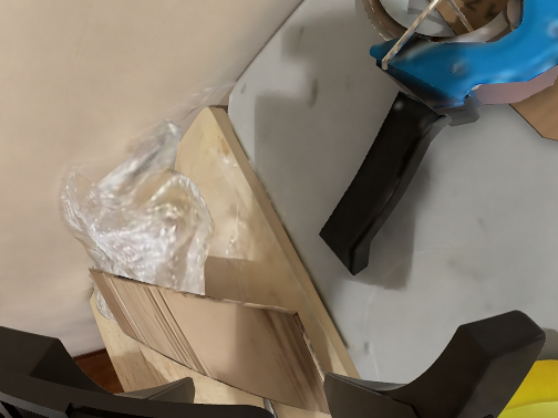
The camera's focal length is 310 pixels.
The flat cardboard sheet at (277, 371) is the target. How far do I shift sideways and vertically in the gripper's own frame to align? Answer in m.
Move the gripper 0.017 m right and 0.077 m down.

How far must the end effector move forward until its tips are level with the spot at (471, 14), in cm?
The spot at (471, 14): 5.8 cm.

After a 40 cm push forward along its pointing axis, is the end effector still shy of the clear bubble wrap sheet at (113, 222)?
Nope

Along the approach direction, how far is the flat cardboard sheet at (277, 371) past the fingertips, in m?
Roughly 0.075 m ahead of the tips.

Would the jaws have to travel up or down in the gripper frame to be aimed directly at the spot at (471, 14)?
To aim directly at the spot at (471, 14), the end effector must shift, in its own frame, up.

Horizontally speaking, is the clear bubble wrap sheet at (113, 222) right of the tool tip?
Nope

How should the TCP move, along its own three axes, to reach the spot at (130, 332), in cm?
The fingertips will meet the spot at (130, 332) after a gripper-frame move of 21.0 cm left, 21.4 cm down and 27.0 cm forward.

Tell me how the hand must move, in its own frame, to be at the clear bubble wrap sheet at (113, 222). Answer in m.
The fingertips will meet the clear bubble wrap sheet at (113, 222) after a gripper-frame move of 0.156 m left, 0.013 m up and 0.196 m forward.

